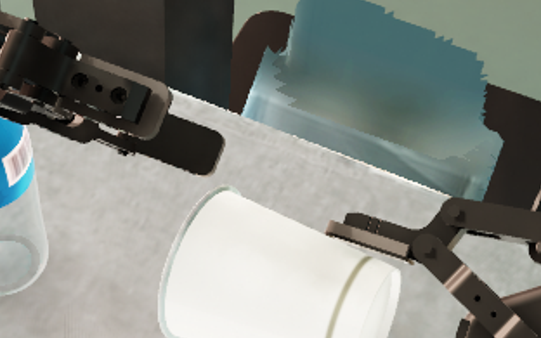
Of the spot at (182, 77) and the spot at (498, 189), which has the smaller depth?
the spot at (182, 77)
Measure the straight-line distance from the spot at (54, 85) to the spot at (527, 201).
1180 mm
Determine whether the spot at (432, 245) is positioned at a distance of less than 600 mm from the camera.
yes
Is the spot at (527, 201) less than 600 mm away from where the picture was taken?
no
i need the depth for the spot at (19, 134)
605 mm
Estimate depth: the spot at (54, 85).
391 mm
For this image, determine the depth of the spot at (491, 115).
1578 mm
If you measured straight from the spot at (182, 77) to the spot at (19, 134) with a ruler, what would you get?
432 mm
